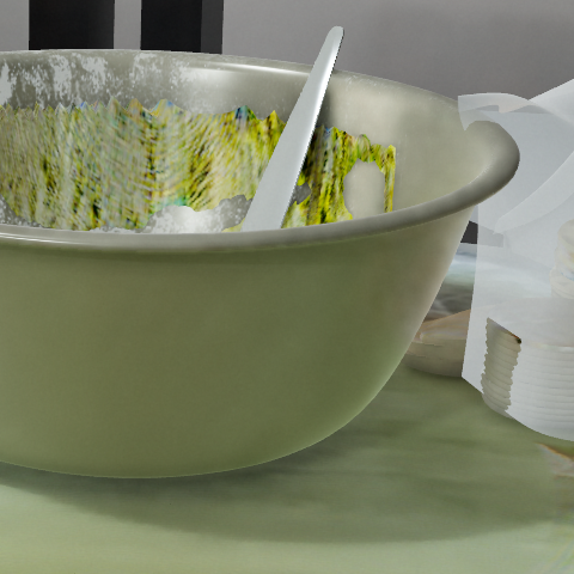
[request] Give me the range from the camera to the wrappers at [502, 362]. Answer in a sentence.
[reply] Its depth is about 38.0 in.
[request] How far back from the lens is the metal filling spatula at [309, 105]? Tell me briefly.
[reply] Looks like 41.0 in.
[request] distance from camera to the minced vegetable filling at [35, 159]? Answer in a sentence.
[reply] It's about 41.6 in away.
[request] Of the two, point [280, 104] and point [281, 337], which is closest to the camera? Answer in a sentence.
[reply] Point [281, 337] is nearer.
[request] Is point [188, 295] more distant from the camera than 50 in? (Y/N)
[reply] N
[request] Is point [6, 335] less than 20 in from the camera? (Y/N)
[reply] N
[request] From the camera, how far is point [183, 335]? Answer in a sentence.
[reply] Point [183, 335] sits about 32.0 in away.
